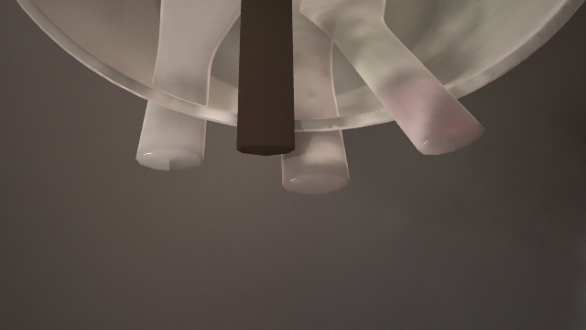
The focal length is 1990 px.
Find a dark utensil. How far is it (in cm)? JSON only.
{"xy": [265, 38], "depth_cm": 49.0}
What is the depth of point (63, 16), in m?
0.507
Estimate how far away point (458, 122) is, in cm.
44.6
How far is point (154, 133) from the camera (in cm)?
47.4
